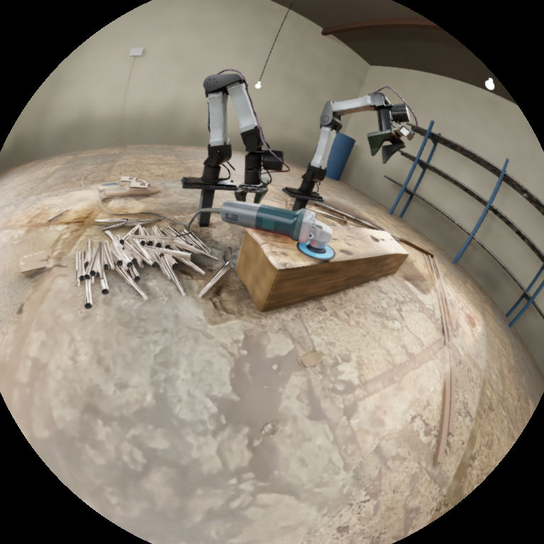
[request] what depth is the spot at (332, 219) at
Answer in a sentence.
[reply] The spot at (332, 219) sits 1339 millimeters from the camera.
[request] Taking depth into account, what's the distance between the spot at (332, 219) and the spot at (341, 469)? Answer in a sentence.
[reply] The real-world distance between the spot at (332, 219) and the spot at (341, 469) is approximately 1352 millimeters.
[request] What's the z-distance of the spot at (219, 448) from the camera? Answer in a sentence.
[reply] The range from the camera to the spot at (219, 448) is 241 millimeters.
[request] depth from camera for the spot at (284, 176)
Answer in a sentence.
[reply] The z-distance from the camera to the spot at (284, 176) is 2086 millimeters.
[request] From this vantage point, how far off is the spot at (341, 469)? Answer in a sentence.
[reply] Relative to the camera, the spot at (341, 469) sits at a depth of 242 millimeters.
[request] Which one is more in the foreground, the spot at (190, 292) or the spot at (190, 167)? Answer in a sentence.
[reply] Comparing the spot at (190, 292) with the spot at (190, 167), the nearer to the camera is the spot at (190, 292).
